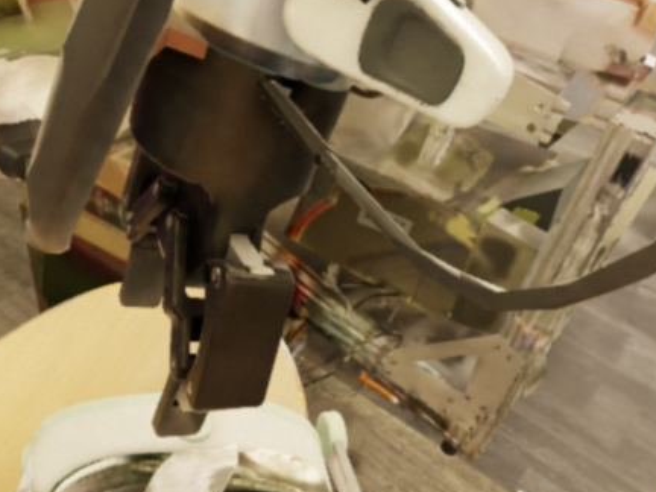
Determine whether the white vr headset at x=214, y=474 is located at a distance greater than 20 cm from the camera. Yes.
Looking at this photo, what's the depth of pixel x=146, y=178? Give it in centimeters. 31
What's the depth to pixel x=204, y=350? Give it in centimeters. 21
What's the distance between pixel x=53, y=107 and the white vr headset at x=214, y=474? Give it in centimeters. 29
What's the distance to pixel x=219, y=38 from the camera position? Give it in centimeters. 20
